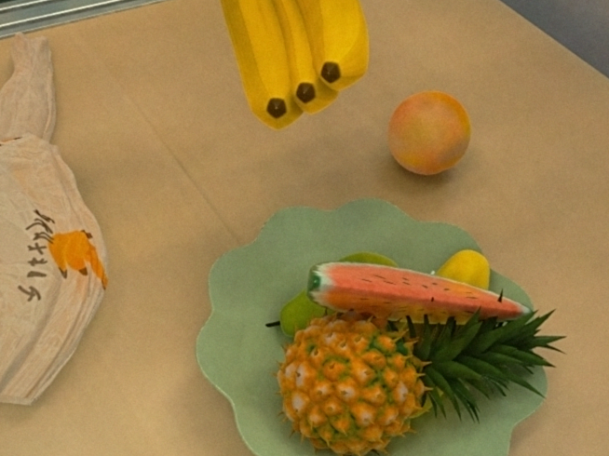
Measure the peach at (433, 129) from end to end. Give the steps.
Real span ≈ 7.5 cm
Edges: (391, 151), (467, 113)
Span in pixels = √((467 − 391)² + (151 − 113)²) = 85 px
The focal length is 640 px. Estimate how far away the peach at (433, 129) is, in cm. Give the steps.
Distance from the camera = focal length × real span / span in pixels = 640 × 7.5 / 85 = 56.5 cm
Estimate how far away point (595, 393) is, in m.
0.50
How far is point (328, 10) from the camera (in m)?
0.37
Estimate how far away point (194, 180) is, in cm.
58.3
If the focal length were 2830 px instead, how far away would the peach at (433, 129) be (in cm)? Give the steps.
Distance from the camera = focal length × real span / span in pixels = 2830 × 7.5 / 85 = 249.7 cm
